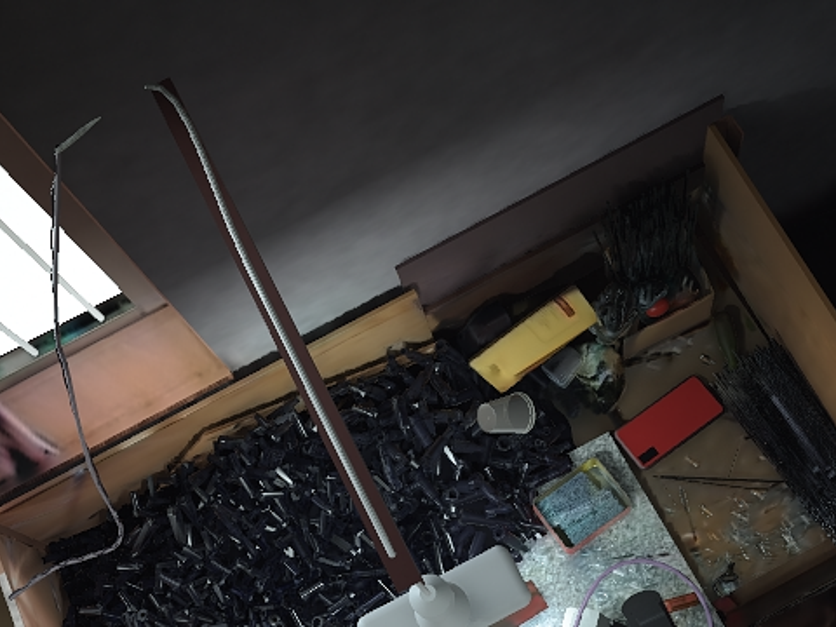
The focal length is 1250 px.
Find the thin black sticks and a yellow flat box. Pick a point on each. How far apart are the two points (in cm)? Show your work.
Thin black sticks: at (659, 246), depth ≈ 188.8 cm
Yellow flat box: at (525, 342), depth ≈ 196.1 cm
Offset across the image ≈ 24.3 cm
Depth offset = 196.1 - 188.8 = 7.3 cm
Straight-line distance = sqrt(offset across the image^2 + depth offset^2) = sqrt(24.3^2 + 7.3^2) = 25.4 cm
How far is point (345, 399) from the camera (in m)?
1.953
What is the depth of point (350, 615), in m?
1.920
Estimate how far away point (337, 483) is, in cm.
194.9
